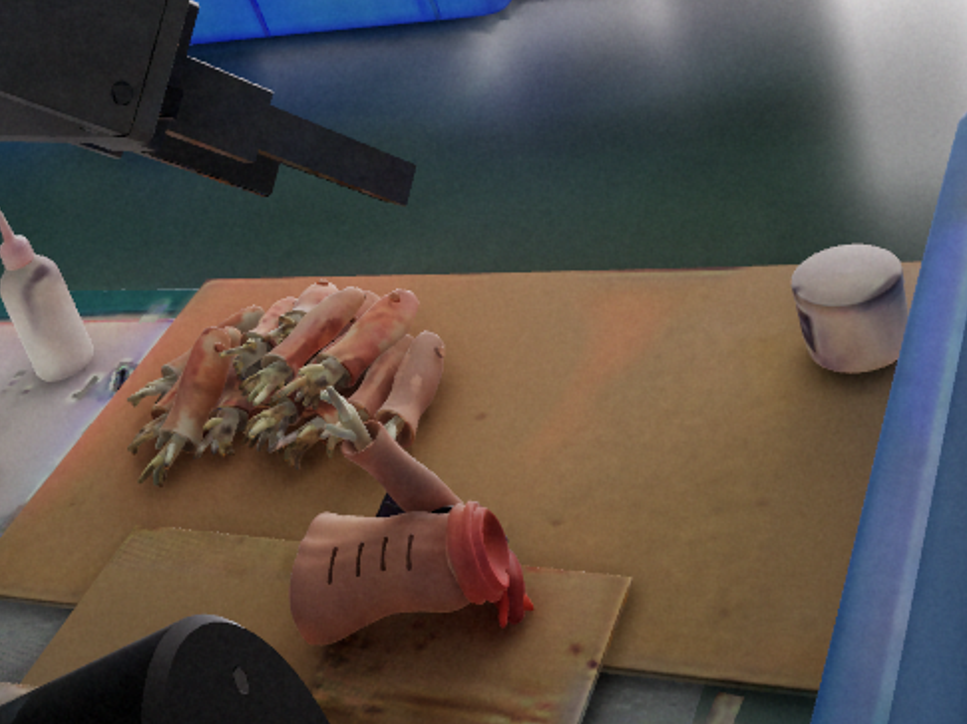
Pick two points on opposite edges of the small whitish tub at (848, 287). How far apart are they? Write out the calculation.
Physical span ≈ 5.2 cm
Edges: (840, 247), (865, 371)
Span in pixels = √((865 - 840)² + (371 - 247)²) = 126 px
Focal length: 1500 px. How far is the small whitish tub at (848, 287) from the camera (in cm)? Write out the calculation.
Depth = focal length × physical span / span in pixels = 1500 × 5.2 / 126 = 61.9 cm
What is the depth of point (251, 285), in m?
0.820
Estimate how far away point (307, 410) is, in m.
0.667
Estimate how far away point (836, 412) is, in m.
0.586
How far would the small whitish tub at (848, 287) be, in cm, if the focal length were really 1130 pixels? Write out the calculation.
Depth = focal length × physical span / span in pixels = 1130 × 5.2 / 126 = 46.6 cm
